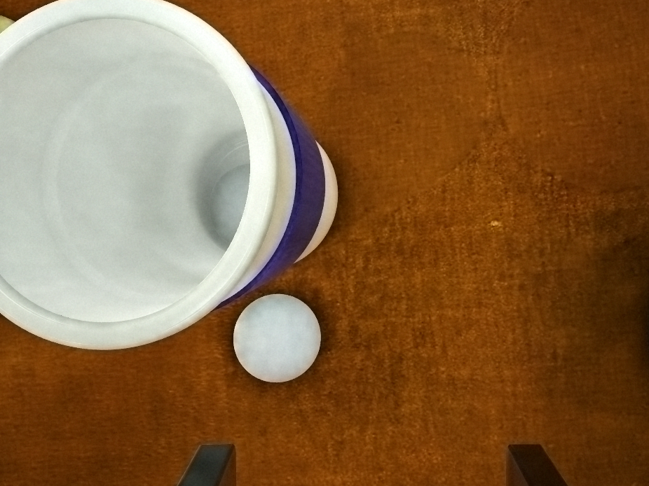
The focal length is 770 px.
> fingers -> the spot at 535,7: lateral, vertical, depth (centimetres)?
7.5 cm to the right, 13.7 cm up and 17.9 cm forward to reach the spot at 535,7.
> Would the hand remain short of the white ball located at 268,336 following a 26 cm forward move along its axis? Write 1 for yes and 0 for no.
0
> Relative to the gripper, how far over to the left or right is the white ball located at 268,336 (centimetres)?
Close to 3.9 cm to the left.
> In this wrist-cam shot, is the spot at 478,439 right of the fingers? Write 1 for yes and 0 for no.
1
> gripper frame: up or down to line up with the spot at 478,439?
For pointing at the spot at 478,439, the required vertical shift in the gripper's frame is down.
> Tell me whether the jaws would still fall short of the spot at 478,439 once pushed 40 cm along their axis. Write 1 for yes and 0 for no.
0
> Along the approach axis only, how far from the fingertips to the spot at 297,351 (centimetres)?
15.2 cm.
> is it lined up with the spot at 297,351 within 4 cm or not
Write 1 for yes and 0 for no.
1
